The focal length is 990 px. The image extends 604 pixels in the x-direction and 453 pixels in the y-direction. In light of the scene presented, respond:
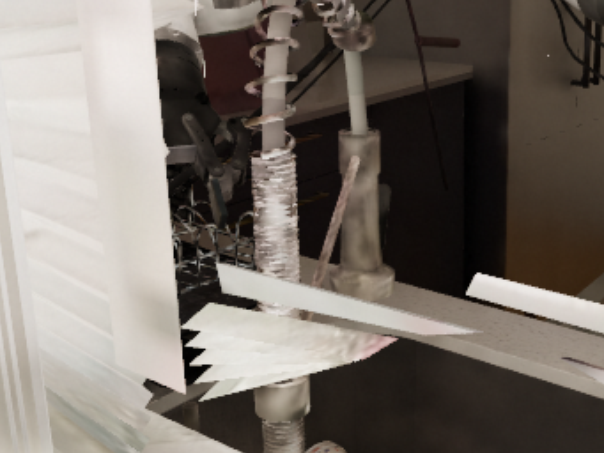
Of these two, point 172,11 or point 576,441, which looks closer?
point 172,11

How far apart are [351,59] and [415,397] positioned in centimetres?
54.2

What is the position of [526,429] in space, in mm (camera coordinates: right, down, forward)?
(241, 217, 1049)

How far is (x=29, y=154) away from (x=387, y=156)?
224.6cm

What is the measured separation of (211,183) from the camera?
80.7cm

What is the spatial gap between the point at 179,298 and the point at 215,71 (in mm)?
1281

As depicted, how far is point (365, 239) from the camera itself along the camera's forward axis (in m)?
0.763

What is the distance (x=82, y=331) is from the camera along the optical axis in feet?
1.723

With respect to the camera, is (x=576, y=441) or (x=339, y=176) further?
(x=339, y=176)

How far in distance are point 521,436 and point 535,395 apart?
5.4cm

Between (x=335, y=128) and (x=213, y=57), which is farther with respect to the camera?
(x=335, y=128)

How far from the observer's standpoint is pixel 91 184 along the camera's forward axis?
1.607 ft

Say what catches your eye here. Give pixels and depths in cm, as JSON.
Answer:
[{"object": "tap spout", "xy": [358, 172], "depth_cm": 74.8}]

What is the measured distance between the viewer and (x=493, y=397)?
1.072m

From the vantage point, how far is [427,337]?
3.659ft

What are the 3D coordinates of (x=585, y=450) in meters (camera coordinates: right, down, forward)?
(0.291, 0.230, 1.004)

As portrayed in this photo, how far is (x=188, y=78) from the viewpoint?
0.845 meters

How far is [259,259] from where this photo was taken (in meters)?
0.555
